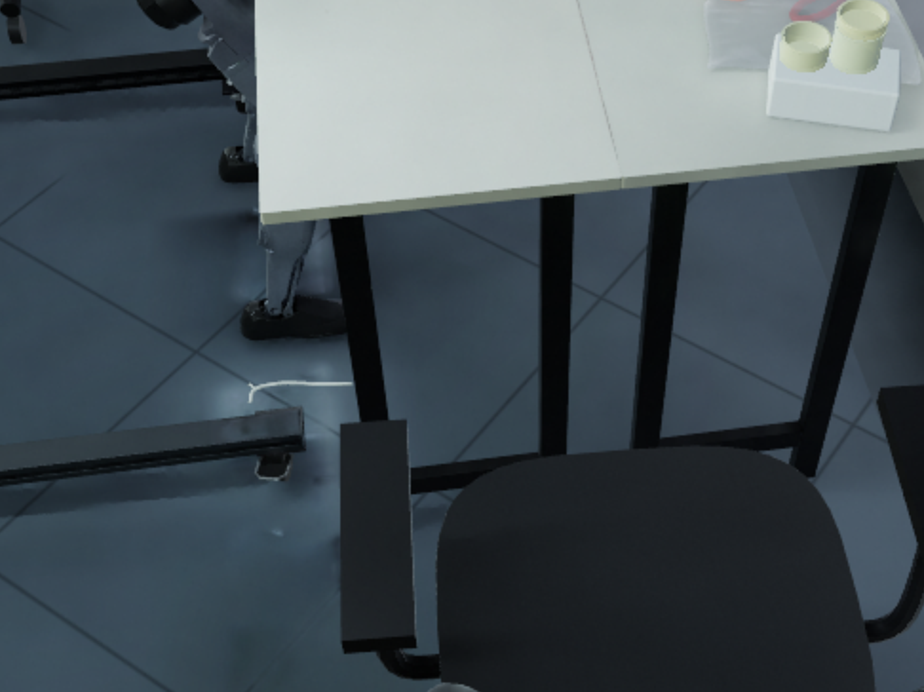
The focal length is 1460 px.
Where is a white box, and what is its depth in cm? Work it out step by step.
Position in the image: (786, 92)
Endpoints: (768, 75), (899, 91)
Span in pixels = sqrt((899 - 768)^2 + (91 - 75)^2) = 132 px
Physical span: about 15.1 cm
Distance = focal length * physical span / span in pixels = 1460 * 15.1 / 132 = 167.0 cm
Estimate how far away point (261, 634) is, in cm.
216.8
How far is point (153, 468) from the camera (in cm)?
234.6
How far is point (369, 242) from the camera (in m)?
2.661
